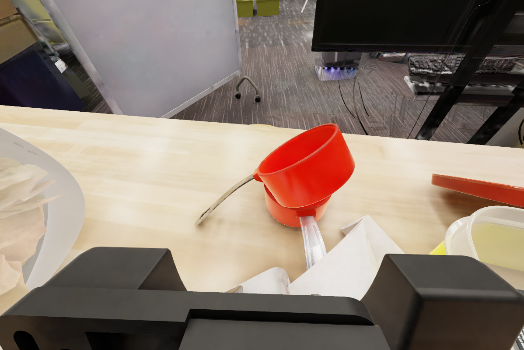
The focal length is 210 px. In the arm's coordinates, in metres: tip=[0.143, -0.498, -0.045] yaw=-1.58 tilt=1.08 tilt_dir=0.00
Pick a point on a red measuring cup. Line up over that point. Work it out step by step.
Red measuring cup: at (315, 155)
Spot straight below the gripper: (272, 294)
Error right in the picture: about 0.028 m
Error up in the picture: about 0.063 m
Picture right, in the arm's axes = (cos(yaw), sin(yaw)) = (cos(-1.58), sin(-1.58)) = (-0.009, -1.000)
Picture up, in the arm's axes = (-sin(yaw), cos(yaw)) = (1.000, -0.009)
Move = error right * picture right + error up * picture up = 0.028 * (-0.009, -1.000) + 0.063 * (1.000, -0.009) = (0.063, -0.029) m
Target = tip + move = (0.143, -0.498) + (0.063, -0.029) = (0.206, -0.527) m
Distance to move = sqrt(0.063^2 + (-0.029)^2) = 0.069 m
Lined up before the move (within 0.02 m)? 0.069 >= 0.02, so no
